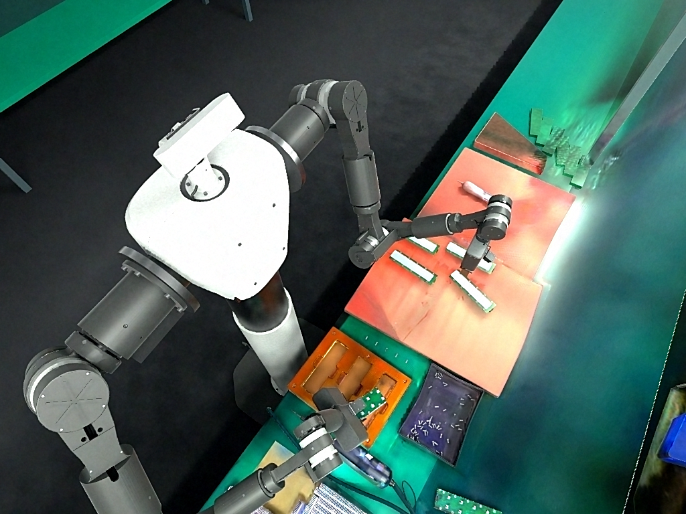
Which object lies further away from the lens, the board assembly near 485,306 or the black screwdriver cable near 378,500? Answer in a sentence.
That would be the board assembly.

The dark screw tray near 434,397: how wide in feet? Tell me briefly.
0.6 feet

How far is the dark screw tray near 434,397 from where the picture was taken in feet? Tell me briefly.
Close to 3.9 feet.

